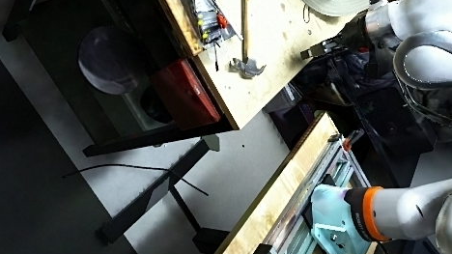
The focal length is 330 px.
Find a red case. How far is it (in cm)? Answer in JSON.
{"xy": [188, 107], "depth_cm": 71.7}
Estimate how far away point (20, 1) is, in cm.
105.2
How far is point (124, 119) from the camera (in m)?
1.197
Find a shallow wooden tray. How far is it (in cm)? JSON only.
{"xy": [196, 47], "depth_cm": 62.9}
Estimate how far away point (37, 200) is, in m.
1.248
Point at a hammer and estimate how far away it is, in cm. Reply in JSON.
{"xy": [249, 44], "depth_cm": 72.7}
